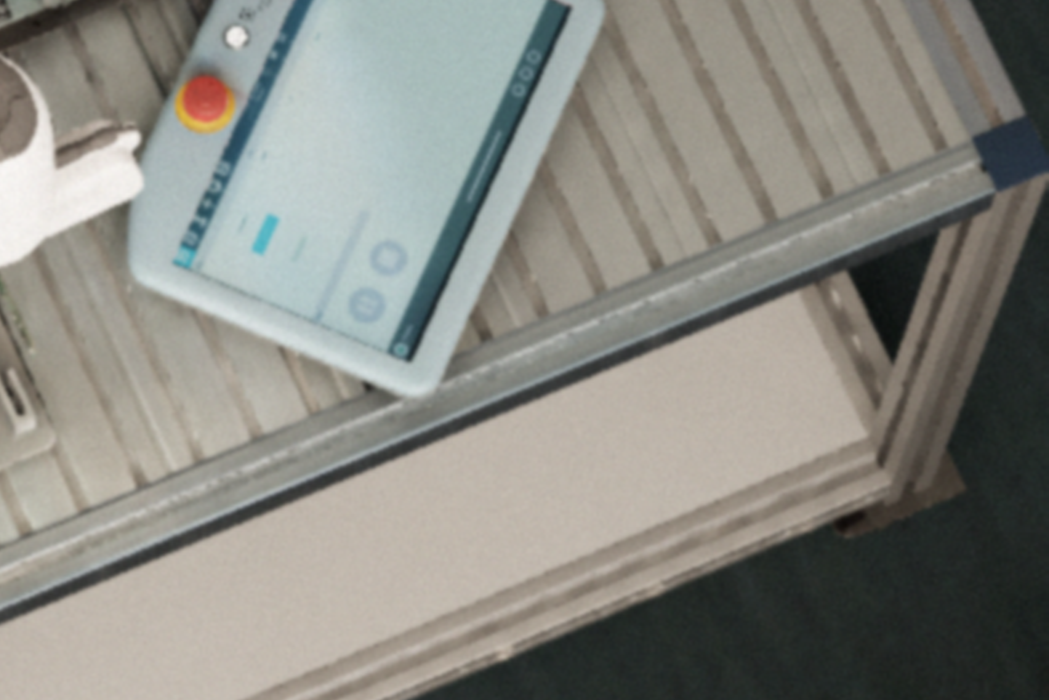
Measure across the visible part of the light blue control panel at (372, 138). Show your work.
Real size ≈ 23.2 cm
Edge pixels: (188, 55), (518, 205)
Apparent size = √((518 - 188)² + (205 - 55)²) = 362 px
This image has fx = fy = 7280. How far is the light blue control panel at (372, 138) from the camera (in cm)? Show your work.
Depth = focal length · real size / apparent size = 7280 · 23.2 / 362 = 466.6 cm
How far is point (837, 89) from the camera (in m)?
4.683
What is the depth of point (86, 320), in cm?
464.7
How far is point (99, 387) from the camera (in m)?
4.648
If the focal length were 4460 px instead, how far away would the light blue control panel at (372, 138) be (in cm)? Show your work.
Depth = focal length · real size / apparent size = 4460 · 23.2 / 362 = 285.8 cm
